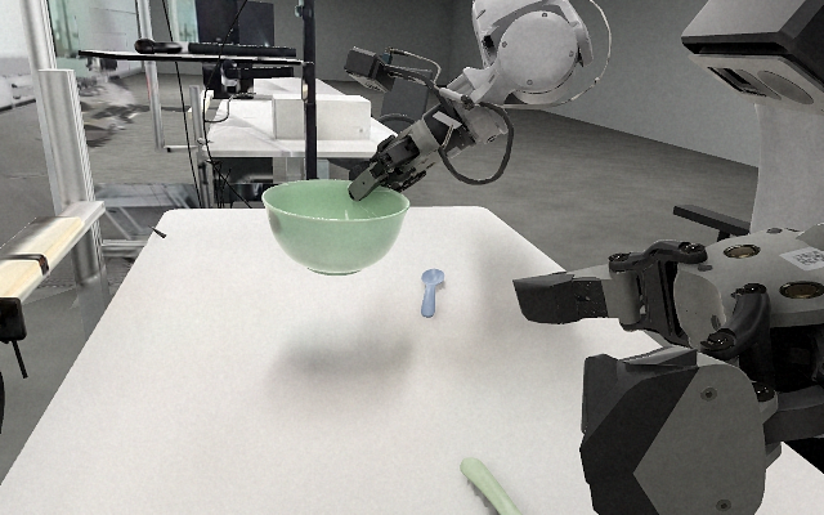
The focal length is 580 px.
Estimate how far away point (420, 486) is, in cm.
49.7
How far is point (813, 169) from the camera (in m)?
0.562
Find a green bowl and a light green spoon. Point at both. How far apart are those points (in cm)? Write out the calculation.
Green bowl: pixel (313, 215), depth ≈ 66.3 cm
Light green spoon: pixel (493, 492), depth ≈ 47.2 cm
Gap in the image plane ≈ 30.0 cm
Depth gap = 66.3 - 47.2 = 19.1 cm
Total distance = sqrt(gap in the image plane^2 + depth gap^2) = sqrt(30.0^2 + 19.1^2) = 35.6 cm
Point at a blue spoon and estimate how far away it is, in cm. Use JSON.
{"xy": [429, 280], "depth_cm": 92.6}
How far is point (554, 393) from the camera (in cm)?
64.3
